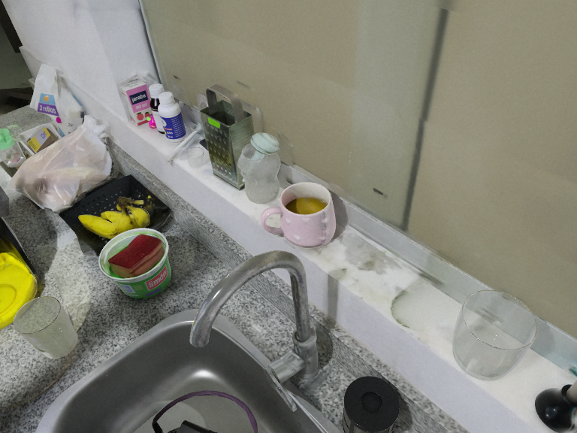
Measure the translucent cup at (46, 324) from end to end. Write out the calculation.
Actual size ≈ 12.7 cm
Edge pixels: (25, 303), (72, 350)
Size in the image = √((72 − 25)² + (350 − 303)²) = 66 px
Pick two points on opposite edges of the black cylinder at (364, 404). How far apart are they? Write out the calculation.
Actual size ≈ 8.6 cm
Edge pixels: (344, 404), (399, 404)
Size in the image = 399 − 344 = 55 px
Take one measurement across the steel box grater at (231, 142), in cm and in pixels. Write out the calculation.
Actual size ≈ 20.7 cm
Edge pixels: (220, 85), (242, 190)
Size in the image = √((242 − 220)² + (190 − 85)²) = 107 px
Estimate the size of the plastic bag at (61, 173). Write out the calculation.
Actual size ≈ 25.3 cm
Edge pixels: (29, 198), (105, 140)
Size in the image = √((105 − 29)² + (198 − 140)²) = 96 px
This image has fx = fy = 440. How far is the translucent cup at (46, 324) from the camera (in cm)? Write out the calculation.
Depth = focal length × actual size / size in the image = 440 × 12.7 / 66 = 84.7 cm
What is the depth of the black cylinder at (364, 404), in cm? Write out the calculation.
Depth = focal length × actual size / size in the image = 440 × 8.6 / 55 = 68.8 cm
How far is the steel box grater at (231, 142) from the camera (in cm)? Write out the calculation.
Depth = focal length × actual size / size in the image = 440 × 20.7 / 107 = 85.1 cm
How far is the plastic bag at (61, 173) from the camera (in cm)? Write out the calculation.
Depth = focal length × actual size / size in the image = 440 × 25.3 / 96 = 116.0 cm
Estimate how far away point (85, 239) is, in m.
1.062
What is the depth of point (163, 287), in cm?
96.5
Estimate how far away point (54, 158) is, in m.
1.136
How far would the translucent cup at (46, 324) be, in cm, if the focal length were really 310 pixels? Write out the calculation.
Depth = focal length × actual size / size in the image = 310 × 12.7 / 66 = 59.7 cm
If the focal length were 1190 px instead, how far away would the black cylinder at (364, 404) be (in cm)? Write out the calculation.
Depth = focal length × actual size / size in the image = 1190 × 8.6 / 55 = 186.1 cm
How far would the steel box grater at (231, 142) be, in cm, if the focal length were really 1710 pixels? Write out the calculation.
Depth = focal length × actual size / size in the image = 1710 × 20.7 / 107 = 330.8 cm
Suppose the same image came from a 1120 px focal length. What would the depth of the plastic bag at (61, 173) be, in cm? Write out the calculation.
Depth = focal length × actual size / size in the image = 1120 × 25.3 / 96 = 295.2 cm
